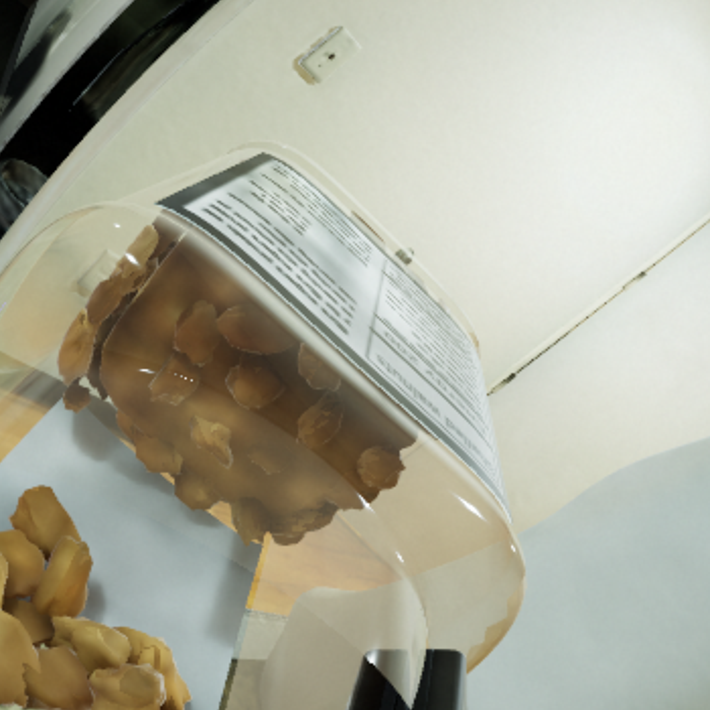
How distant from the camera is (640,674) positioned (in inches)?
8.65

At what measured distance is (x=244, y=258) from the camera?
4.46 inches

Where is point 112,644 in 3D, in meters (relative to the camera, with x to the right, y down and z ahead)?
(-0.063, 0.072, 0.151)

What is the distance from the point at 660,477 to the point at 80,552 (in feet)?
0.795

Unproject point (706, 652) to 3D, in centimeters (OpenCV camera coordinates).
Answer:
(13.0, 11.6, 21.0)

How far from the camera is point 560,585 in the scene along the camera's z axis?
0.258 m

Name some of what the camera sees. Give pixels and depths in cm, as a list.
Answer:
- brown flake (47, 686): 12.5 cm

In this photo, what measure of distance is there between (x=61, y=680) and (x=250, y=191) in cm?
11.9

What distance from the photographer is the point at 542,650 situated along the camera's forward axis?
24.7 cm

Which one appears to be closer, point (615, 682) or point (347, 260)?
point (347, 260)

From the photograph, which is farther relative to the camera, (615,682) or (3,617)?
(615,682)

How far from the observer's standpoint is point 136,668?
0.143 m

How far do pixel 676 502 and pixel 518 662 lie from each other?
0.312ft

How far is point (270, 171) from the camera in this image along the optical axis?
169 mm

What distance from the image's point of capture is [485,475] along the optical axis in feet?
0.422

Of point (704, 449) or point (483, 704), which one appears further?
point (704, 449)

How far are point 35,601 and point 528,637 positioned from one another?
19.4 cm

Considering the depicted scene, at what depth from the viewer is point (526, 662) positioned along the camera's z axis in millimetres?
248
